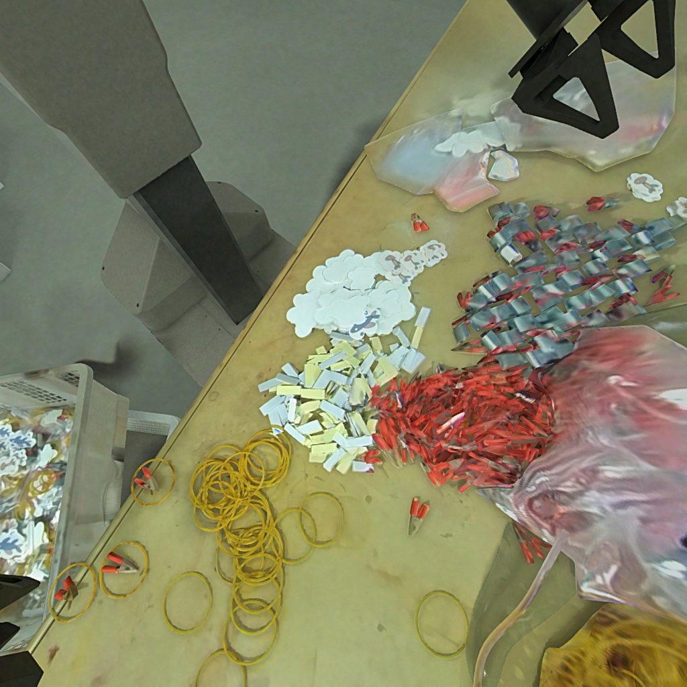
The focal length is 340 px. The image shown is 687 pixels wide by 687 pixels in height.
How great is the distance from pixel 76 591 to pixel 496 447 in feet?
1.401

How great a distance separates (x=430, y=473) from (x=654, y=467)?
0.612 ft

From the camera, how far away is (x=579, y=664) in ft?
0.875

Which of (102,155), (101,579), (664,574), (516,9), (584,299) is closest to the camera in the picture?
(664,574)

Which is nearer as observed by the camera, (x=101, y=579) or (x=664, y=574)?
(x=664, y=574)

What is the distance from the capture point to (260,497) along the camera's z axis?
13.74 inches

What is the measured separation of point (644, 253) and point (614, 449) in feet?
0.898

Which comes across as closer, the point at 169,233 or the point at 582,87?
the point at 582,87

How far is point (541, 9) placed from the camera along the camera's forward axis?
28.4 cm

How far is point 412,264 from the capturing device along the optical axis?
44.9cm

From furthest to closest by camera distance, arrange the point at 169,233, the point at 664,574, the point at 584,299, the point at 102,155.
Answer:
the point at 169,233, the point at 102,155, the point at 584,299, the point at 664,574

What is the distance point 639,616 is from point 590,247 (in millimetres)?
389

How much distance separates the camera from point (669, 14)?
28.7 centimetres

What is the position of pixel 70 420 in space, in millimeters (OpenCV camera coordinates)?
(-644, 181, 805)

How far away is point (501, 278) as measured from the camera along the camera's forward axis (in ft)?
1.373

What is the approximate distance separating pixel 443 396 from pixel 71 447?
680 mm

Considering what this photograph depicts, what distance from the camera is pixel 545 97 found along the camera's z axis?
301mm

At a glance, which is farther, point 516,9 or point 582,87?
point 582,87

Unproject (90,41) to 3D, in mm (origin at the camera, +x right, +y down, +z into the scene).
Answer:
(-298, -354, 402)

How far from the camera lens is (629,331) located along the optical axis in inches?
14.83

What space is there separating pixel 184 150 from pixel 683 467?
742 mm

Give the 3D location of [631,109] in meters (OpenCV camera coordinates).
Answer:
(0.427, -0.347, 0.507)

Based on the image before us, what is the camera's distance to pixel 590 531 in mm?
287
